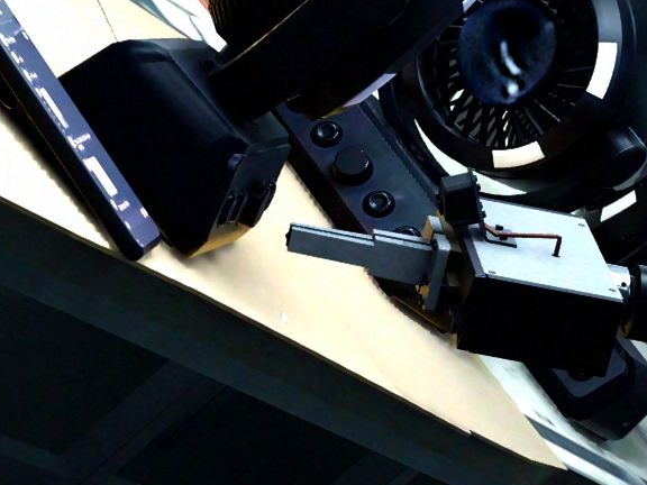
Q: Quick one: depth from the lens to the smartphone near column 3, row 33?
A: 180 centimeters
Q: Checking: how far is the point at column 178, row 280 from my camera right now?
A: 187 centimeters
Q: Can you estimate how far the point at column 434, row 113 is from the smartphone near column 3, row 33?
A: 69 centimeters
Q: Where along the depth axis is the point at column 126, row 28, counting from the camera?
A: 231 centimeters
